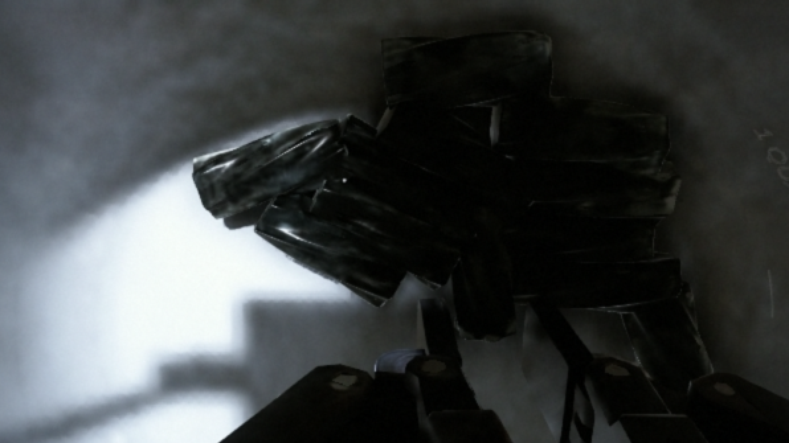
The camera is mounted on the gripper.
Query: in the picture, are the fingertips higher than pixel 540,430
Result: Yes.
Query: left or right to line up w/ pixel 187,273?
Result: Left.
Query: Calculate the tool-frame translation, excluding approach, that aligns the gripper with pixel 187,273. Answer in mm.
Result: Left 85 millimetres, up 14 millimetres.
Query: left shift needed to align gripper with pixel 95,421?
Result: Yes.
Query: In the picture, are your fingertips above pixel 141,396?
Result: Yes.
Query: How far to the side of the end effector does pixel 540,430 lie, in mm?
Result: Right 23 millimetres.
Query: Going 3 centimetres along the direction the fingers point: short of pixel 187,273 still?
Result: No.
